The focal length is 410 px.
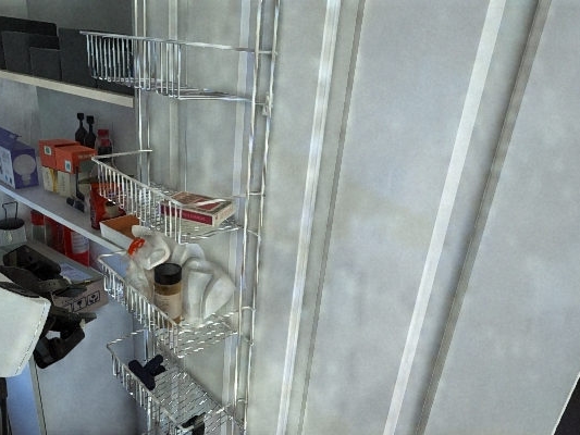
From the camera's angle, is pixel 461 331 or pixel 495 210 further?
pixel 461 331

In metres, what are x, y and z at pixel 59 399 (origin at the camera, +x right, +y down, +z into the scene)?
(-0.842, 0.666, 1.504)

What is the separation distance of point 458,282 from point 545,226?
0.10 metres

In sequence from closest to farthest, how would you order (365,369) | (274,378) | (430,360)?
1. (430,360)
2. (365,369)
3. (274,378)

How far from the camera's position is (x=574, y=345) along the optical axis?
35.8 centimetres

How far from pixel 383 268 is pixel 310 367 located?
219 millimetres

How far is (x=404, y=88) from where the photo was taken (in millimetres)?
418

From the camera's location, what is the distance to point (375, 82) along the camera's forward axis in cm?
43.9

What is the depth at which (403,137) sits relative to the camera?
0.43 m

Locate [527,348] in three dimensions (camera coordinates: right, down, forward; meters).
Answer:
(0.223, 0.123, 0.385)

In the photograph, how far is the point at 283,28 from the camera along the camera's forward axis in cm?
50.5

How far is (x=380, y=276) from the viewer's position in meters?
0.49

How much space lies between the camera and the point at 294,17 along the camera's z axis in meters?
0.49

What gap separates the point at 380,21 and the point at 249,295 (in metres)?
0.44

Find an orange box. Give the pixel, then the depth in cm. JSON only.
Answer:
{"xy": [49, 154], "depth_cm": 133.0}

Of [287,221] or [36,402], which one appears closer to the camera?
[287,221]

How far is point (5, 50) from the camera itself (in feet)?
3.94

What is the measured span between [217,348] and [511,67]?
65.3 centimetres
